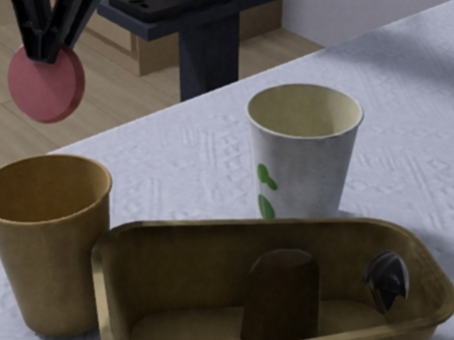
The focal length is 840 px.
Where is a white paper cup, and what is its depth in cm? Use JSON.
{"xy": [308, 120], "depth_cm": 54.7}
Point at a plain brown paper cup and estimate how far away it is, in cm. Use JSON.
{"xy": [45, 238], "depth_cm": 42.2}
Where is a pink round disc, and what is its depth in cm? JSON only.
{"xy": [28, 89], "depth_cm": 41.5}
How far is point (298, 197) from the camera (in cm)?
51.4
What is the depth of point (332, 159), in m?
0.50
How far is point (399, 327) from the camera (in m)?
0.39
